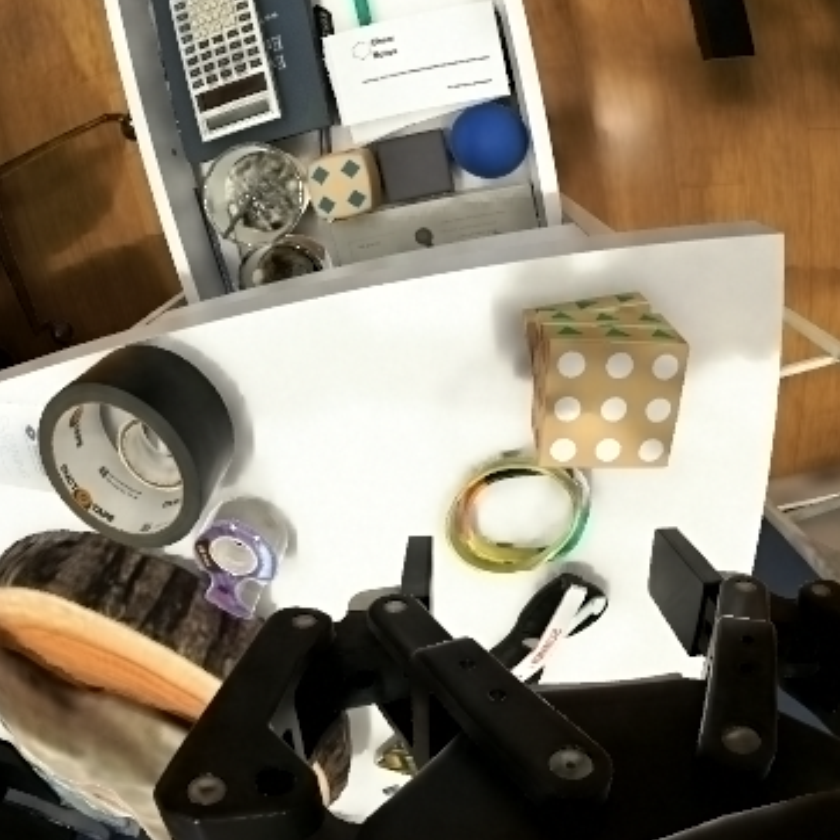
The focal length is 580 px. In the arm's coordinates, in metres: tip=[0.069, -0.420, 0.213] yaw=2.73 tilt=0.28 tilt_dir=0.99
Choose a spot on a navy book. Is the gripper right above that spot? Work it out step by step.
Navy book: at (295, 12)
Going straight down, the gripper lands at: (512, 377)
Gap right in the image ≈ -0.155 m
Gap up in the image ≈ 0.223 m
Image right, in the arm's axes = (cos(yaw), sin(yaw)) = (cos(2.73), sin(2.73)) = (-0.916, 0.400)
Image up, in the arm's axes = (-sin(yaw), cos(yaw)) = (-0.400, -0.916)
Move = gap right × image right + gap up × image up = -0.155 × (-0.916, 0.400) + 0.223 × (-0.400, -0.916) = (0.053, -0.266) m
Target = tip + move = (0.069, -0.420) + (0.053, -0.266) = (0.122, -0.686) m
Length of the move = √(0.053² + (-0.266)²) = 0.271 m
Lined up (within 0.02 m)? 0.271 ≥ 0.02, so no
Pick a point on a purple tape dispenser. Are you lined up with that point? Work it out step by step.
Purple tape dispenser: at (254, 560)
Going straight down, the gripper lands at: (512, 377)
Gap right in the image ≈ -0.146 m
Gap up in the image ≈ -0.110 m
Image right, in the arm's axes = (cos(yaw), sin(yaw)) = (cos(2.73), sin(2.73)) = (-0.916, 0.400)
Image up, in the arm's axes = (-sin(yaw), cos(yaw)) = (-0.400, -0.916)
Move = gap right × image right + gap up × image up = -0.146 × (-0.916, 0.400) + (-0.110) × (-0.400, -0.916) = (0.178, 0.042) m
Target = tip + move = (0.069, -0.420) + (0.178, 0.042) = (0.247, -0.378) m
Length of the move = √(0.178² + 0.042²) = 0.183 m
Lined up (within 0.02 m)? 0.183 ≥ 0.02, so no
